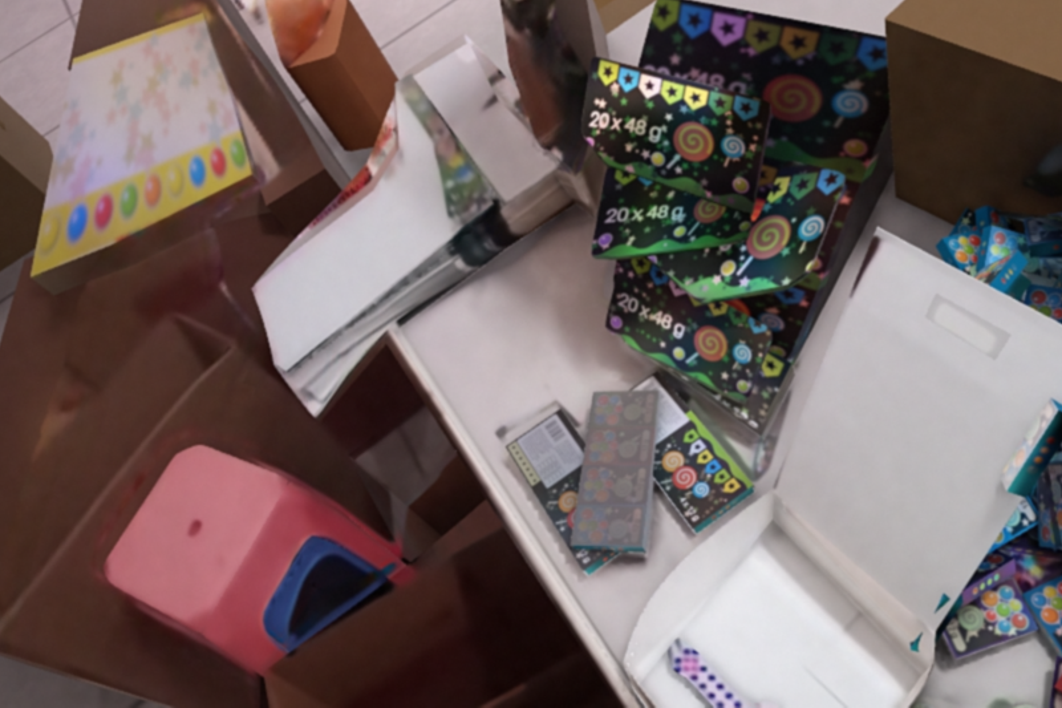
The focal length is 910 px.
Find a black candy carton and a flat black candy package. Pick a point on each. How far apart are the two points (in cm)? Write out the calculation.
Black candy carton: pixel (718, 142), depth ~ 99.5 cm
Flat black candy package: pixel (686, 480), depth ~ 98.6 cm
Difference across the image ~ 36.7 cm
Depth difference = 99.5 - 98.6 = 0.9 cm
Distance = sqrt(difference across the image**2 + depth difference**2) = sqrt(36.7**2 + 0.9**2) = 36.7 cm
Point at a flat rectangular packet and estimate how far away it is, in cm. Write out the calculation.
Position in the image: (633, 427)
Edge pixels: (582, 465), (652, 472)
Apparent size = sqrt((652 - 582)**2 + (472 - 465)**2) = 70 px
Physical size ~ 8.1 cm
Depth = focal length * physical size / apparent size = 910 * 8.1 / 70 = 105.3 cm
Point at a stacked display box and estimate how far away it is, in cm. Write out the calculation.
Position in the image: (756, 267)
Edge pixels: (687, 293), (844, 186)
Apparent size = sqrt((844 - 687)**2 + (293 - 186)**2) = 190 px
Physical size ~ 20.3 cm
Depth = focal length * physical size / apparent size = 910 * 20.3 / 190 = 97.2 cm
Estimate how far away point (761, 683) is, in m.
0.859
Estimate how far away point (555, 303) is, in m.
1.208
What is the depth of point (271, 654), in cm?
131.5
